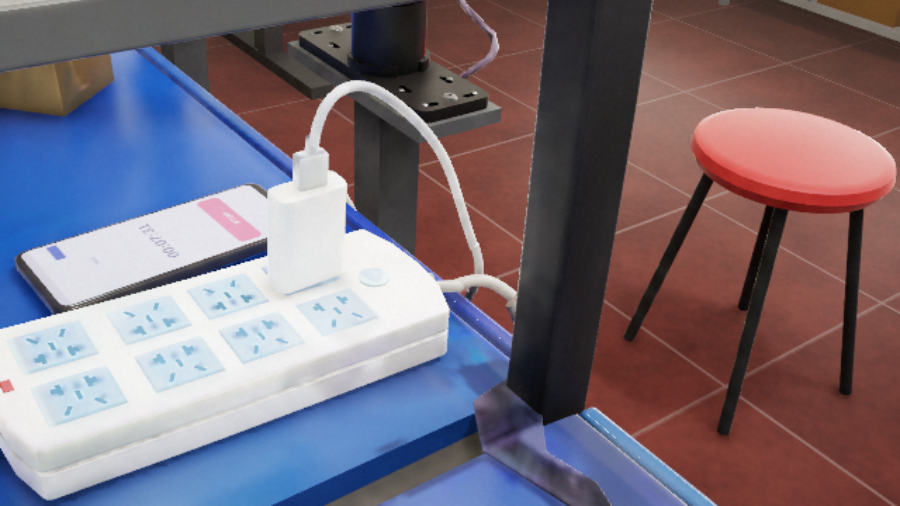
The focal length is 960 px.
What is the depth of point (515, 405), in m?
0.50
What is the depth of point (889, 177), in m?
1.48
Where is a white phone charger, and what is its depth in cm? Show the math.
Position in the image: (294, 248)
Endpoints: (267, 214), (345, 214)
Size in pixels = 345 - 267 = 78 px
Real size ≈ 4.1 cm
Distance from the camera = focal length × real size / size in pixels = 960 × 4.1 / 78 = 50.5 cm
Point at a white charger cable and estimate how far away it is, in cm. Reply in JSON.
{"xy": [342, 92], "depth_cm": 47.6}
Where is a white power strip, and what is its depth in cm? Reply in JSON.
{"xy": [213, 342], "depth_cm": 47.4}
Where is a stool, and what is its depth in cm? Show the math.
Position in the image: (809, 151)
Endpoints: (720, 415), (822, 116)
Size in pixels = √((822 - 720)² + (415 - 116)²) = 316 px
Real size ≈ 53.4 cm
Distance from the camera = focal length × real size / size in pixels = 960 × 53.4 / 316 = 162.2 cm
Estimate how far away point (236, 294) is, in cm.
50.9
